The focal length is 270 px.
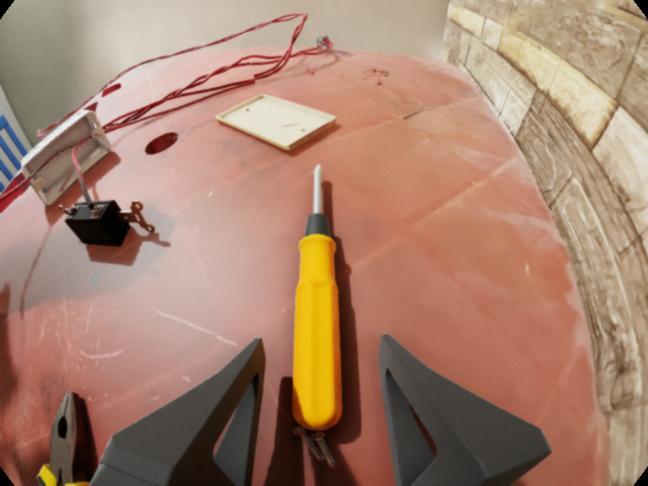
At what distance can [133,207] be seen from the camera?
0.152 meters

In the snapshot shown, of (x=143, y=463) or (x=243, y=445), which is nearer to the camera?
(x=143, y=463)

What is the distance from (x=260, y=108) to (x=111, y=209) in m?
0.195

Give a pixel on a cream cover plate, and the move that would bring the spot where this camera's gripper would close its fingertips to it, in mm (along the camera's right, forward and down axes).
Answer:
(263, 106), offset (-67, 168, -200)

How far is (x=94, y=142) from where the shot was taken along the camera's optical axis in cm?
24.7

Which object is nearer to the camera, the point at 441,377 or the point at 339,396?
the point at 441,377

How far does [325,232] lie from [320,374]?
0.250 ft

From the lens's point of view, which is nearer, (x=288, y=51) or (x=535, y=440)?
(x=535, y=440)

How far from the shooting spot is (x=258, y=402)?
9.3 centimetres

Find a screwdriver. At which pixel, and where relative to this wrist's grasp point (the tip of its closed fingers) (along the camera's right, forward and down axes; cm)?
(310, 357), offset (-0.5, -0.4, 0.3)

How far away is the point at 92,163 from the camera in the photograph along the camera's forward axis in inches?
9.13

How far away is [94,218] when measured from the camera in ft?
0.453

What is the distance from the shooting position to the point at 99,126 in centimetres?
21.7

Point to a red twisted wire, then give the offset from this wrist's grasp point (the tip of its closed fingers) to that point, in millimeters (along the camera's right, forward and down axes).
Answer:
[321,40], offset (-4, 380, -499)

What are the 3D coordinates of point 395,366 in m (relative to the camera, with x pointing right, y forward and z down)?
(0.024, 0.084, 0.042)

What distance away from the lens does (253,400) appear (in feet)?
0.295

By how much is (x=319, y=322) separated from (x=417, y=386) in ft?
0.191

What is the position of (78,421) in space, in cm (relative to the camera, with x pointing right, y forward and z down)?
(-13.6, 8.2, 9.9)

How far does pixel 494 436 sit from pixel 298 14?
0.612m

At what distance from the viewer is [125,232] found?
0.545ft
